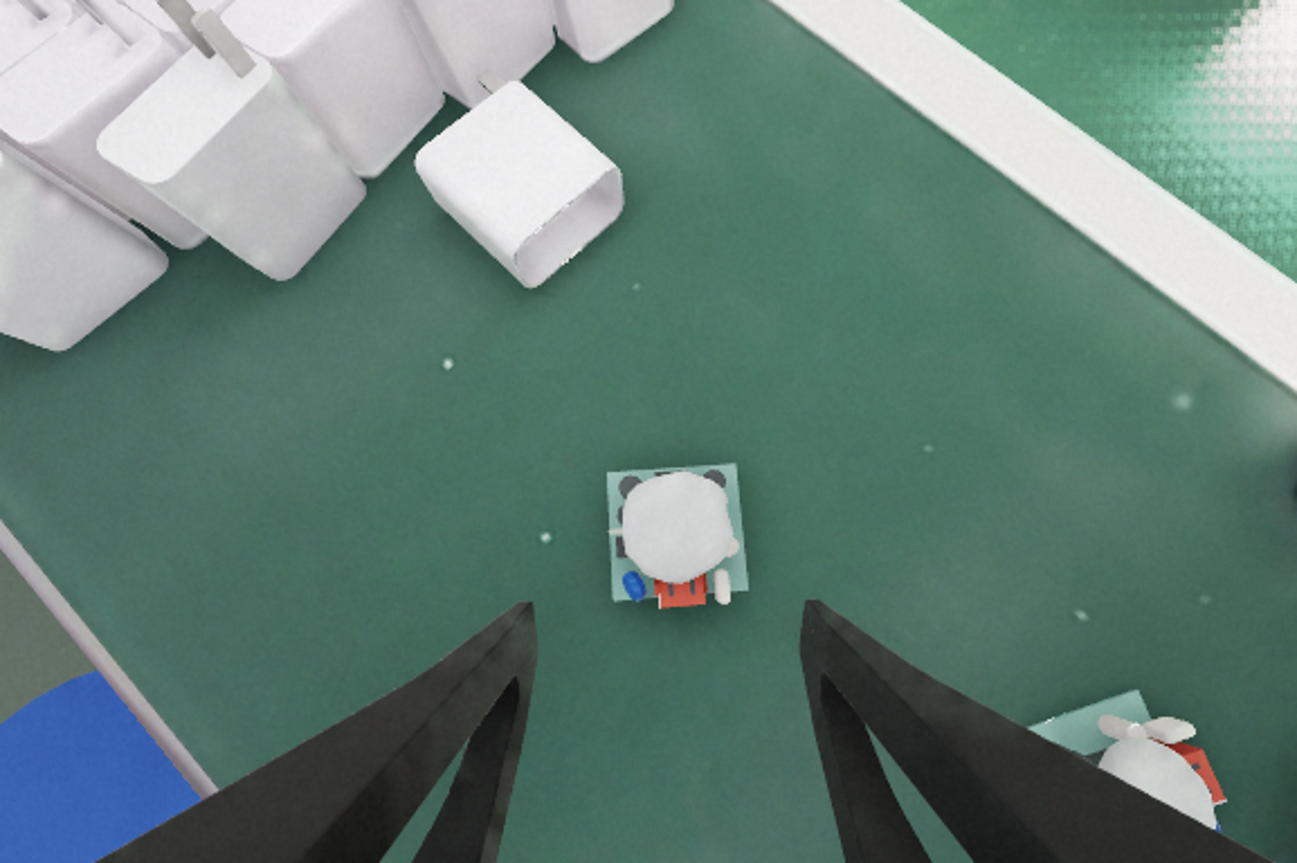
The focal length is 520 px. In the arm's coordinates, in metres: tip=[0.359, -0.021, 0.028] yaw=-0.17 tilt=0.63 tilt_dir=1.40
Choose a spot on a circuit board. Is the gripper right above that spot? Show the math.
Circuit board: pixel (677, 524)
Where the gripper would land: (667, 606)
Offset right in the picture ≈ 0.003 m
Offset up in the picture ≈ 0.025 m
Picture right, in the arm's axes = (cos(yaw), sin(yaw)) = (cos(-0.17), sin(-0.17)) = (0.986, -0.169)
Picture up, in the arm's axes = (-sin(yaw), cos(yaw)) = (0.169, 0.986)
Move = offset right × picture right + offset up × picture up = 0.003 × (0.986, -0.169) + 0.025 × (0.169, 0.986) = (0.007, 0.024) m
Target = tip + move = (0.359, -0.021) + (0.007, 0.024) = (0.366, 0.003) m
Distance to move = √(0.007² + 0.024²) = 0.025 m
Lined up (within 0.02 m)? 0.025 ≥ 0.02, so no
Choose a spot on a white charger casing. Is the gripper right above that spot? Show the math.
White charger casing: pixel (252, 140)
Where the gripper would land: (667, 606)
Offset right in the picture ≈ -0.126 m
Offset up in the picture ≈ 0.140 m
Picture right, in the arm's axes = (cos(yaw), sin(yaw)) = (cos(-0.17), sin(-0.17)) = (0.986, -0.169)
Picture up, in the arm's axes = (-sin(yaw), cos(yaw)) = (0.169, 0.986)
Move = offset right × picture right + offset up × picture up = -0.126 × (0.986, -0.169) + 0.140 × (0.169, 0.986) = (-0.101, 0.159) m
Target = tip + move = (0.359, -0.021) + (-0.101, 0.159) = (0.258, 0.138) m
Distance to move = √((-0.101)² + 0.159²) = 0.188 m
Lined up (within 0.02 m)? 0.188 ≥ 0.02, so no
